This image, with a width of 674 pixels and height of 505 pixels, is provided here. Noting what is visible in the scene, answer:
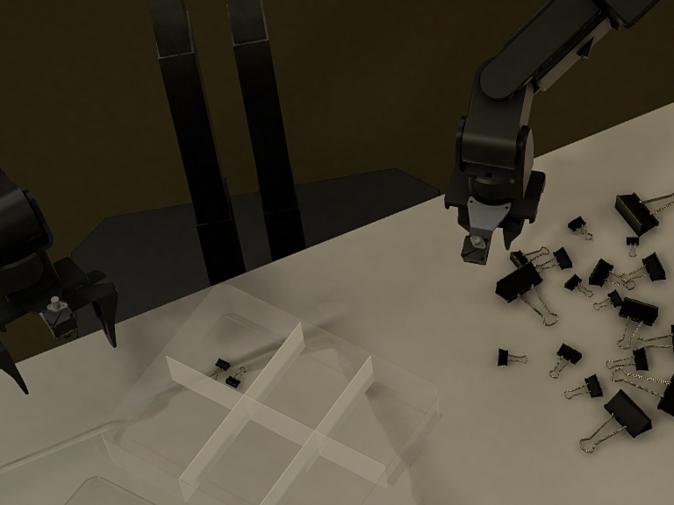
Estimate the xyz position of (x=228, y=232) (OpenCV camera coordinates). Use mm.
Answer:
(-151, -27, 2597)

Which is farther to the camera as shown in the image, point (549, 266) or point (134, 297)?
point (134, 297)

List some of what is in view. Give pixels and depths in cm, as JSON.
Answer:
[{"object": "clear plastic container", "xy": [355, 437], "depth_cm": 209.0}, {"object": "extra large black clip", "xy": [629, 209], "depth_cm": 222.8}]

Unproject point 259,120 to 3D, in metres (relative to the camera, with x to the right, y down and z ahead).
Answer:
(-0.101, -0.172, 2.431)

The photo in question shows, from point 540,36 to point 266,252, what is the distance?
1.097m

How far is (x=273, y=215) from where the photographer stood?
101.62 inches

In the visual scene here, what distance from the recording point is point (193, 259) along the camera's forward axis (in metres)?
2.987

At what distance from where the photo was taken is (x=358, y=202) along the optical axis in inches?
119.23

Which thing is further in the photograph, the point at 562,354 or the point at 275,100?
the point at 275,100

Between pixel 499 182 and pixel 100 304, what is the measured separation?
44.6cm

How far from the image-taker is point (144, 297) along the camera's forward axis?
116.12 inches

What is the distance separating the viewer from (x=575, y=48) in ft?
6.460

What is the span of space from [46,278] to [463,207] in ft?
1.554

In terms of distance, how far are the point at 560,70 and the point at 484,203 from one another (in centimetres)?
16.8

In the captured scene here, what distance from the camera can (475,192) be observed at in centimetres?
204.4

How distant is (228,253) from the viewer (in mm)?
2633

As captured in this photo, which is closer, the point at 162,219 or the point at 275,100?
the point at 275,100

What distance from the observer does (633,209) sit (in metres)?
2.234
